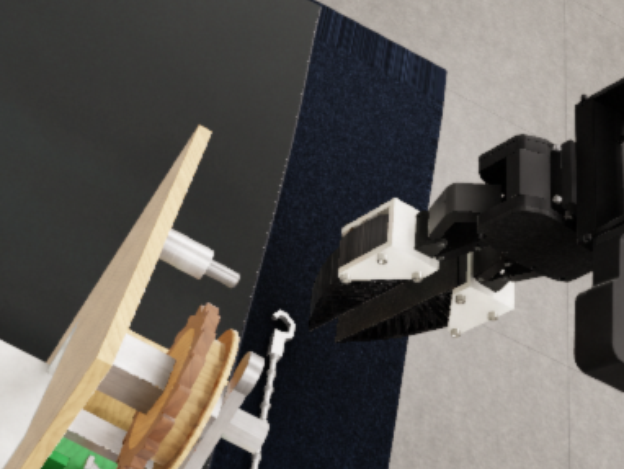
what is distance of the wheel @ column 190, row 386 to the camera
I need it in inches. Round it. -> approx. 26 in
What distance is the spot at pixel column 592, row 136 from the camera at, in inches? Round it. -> approx. 31 in
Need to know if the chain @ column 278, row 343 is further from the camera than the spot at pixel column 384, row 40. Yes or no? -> no
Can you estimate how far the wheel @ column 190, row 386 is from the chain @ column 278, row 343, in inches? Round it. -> approx. 16 in
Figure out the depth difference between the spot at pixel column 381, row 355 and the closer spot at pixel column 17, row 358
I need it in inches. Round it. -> approx. 12 in
